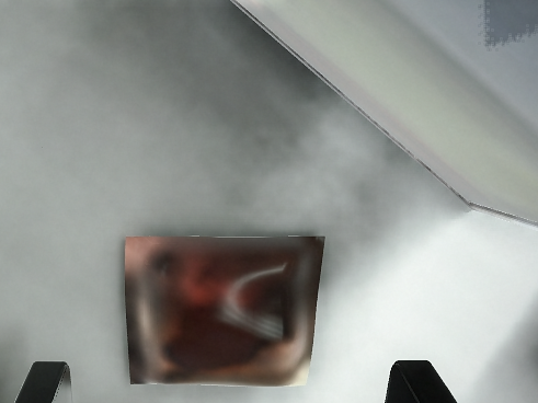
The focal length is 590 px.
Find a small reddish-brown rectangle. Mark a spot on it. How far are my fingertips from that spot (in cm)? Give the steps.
Where the fingertips would meet: at (228, 383), depth ≈ 12.9 cm
Small reddish-brown rectangle: at (258, 290), depth ≈ 16.0 cm
Forward = object depth - fingertip depth = 16.0 - 12.9 = 3.1 cm
Right of the fingertips ≈ 1.0 cm
Down from the fingertips ≈ -1.9 cm
Total distance = √(forward² + right² + down²) = √(3.1² + 1.0² + (-1.9)²) = 3.8 cm
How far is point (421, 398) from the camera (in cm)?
10.6
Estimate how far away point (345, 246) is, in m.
0.174
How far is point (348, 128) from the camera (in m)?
0.165
